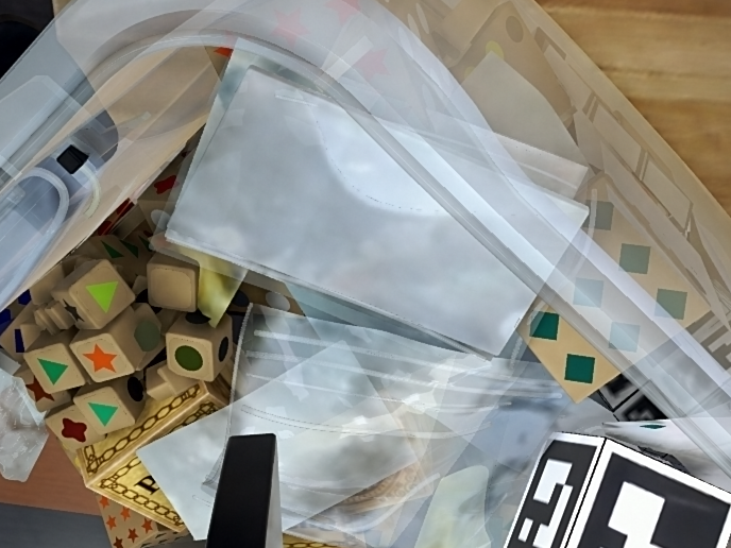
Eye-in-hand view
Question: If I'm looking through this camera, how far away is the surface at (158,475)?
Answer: 37.5 cm.

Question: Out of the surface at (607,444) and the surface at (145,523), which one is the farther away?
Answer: The surface at (145,523).

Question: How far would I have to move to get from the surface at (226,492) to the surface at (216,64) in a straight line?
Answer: 20.1 cm.

